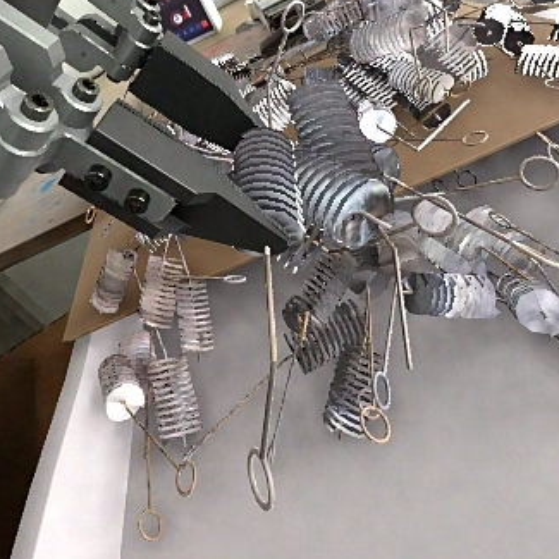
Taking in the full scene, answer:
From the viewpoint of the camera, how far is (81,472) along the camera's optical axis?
0.259m

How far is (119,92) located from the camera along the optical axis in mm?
630

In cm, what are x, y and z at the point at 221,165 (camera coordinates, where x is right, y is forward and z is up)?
(-3.4, 22.1, 6.8)

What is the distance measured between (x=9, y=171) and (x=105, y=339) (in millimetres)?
252

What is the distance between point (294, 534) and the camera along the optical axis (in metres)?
0.228

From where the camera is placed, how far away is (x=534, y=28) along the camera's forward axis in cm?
29.2

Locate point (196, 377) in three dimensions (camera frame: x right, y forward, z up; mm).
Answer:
(-56, 290, -48)

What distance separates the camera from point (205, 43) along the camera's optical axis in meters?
0.617

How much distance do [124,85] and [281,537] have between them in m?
0.676

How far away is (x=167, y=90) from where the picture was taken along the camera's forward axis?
0.382 feet

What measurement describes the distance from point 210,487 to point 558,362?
174mm

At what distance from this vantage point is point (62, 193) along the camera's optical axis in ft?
1.464

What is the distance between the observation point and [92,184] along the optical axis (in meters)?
0.083

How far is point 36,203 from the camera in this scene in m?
0.456

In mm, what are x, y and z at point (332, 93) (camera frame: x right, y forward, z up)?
(18, 135, 68)
